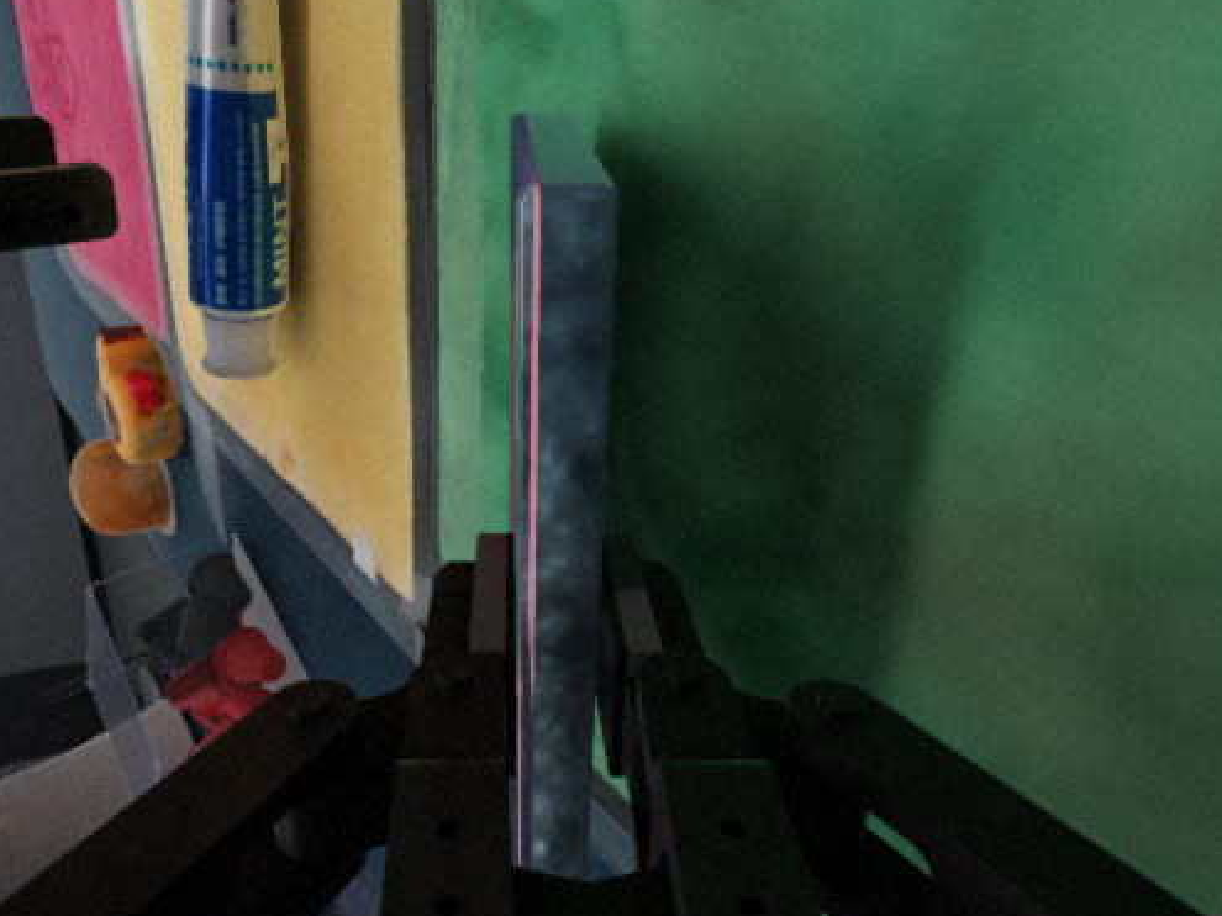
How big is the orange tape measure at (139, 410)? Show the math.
Real size ≈ 8.8 cm
Edges: (113, 326), (155, 461)
Size in the image = √((155 − 113)² + (461 − 326)²) = 141 px
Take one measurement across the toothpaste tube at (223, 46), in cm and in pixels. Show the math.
Real size ≈ 3.2 cm
Edges: (183, 47), (281, 46)
Size in the image = √((281 − 183)² + (47 − 46)²) = 98 px
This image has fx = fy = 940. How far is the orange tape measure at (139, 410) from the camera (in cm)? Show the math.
Depth = focal length × real size / size in the image = 940 × 8.8 / 141 = 58.7 cm
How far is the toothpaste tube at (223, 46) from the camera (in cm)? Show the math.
Depth = focal length × real size / size in the image = 940 × 3.2 / 98 = 30.7 cm
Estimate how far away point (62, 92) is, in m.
0.645
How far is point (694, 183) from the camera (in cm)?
18.2
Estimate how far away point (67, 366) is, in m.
0.917
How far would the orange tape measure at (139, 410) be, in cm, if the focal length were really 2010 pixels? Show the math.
Depth = focal length × real size / size in the image = 2010 × 8.8 / 141 = 125.4 cm
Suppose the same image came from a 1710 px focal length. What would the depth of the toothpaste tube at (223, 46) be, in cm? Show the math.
Depth = focal length × real size / size in the image = 1710 × 3.2 / 98 = 55.8 cm
